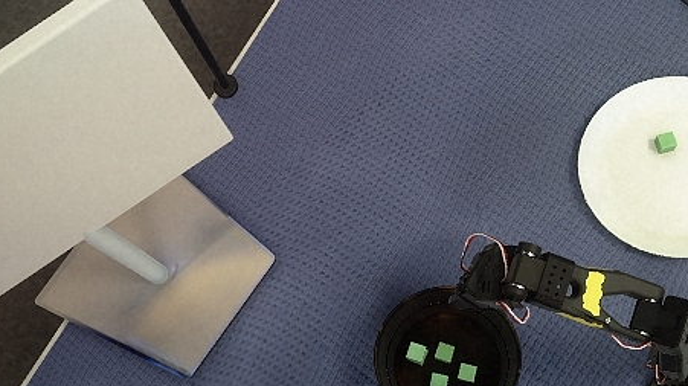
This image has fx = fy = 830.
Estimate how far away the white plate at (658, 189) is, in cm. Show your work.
True span ≈ 24.5 cm
Edges: (679, 76), (679, 257)
Apparent span = 257 - 76 = 181 px
Distance from the camera = focal length × true span / apparent span = 830 × 24.5 / 181 = 112.3 cm
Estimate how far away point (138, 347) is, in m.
1.118
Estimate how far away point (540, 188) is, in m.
1.101
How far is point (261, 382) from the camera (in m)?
1.098
